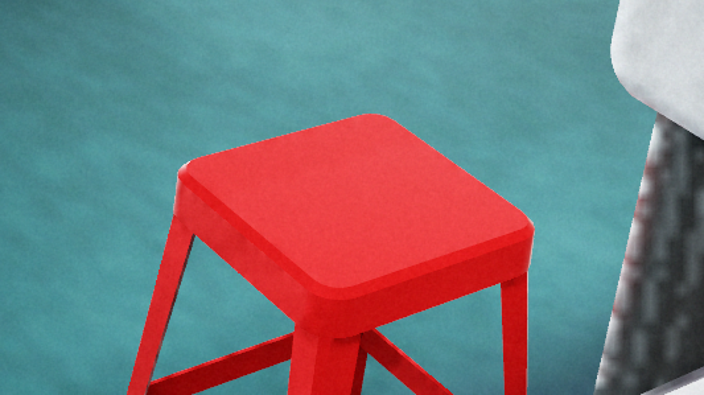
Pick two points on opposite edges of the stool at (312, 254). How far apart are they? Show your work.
Physical size ≈ 37.6 cm
Opposite edges: (163, 254), (532, 254)
Apparent size = 532 - 163 = 369 px
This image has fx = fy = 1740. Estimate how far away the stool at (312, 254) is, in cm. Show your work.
Depth = focal length · physical size / apparent size = 1740 · 37.6 / 369 = 177.3 cm
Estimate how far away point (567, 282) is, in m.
2.47
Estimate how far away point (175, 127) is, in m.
2.71
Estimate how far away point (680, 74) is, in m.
1.11
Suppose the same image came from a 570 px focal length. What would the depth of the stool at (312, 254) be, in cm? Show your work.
Depth = focal length · physical size / apparent size = 570 · 37.6 / 369 = 58.1 cm
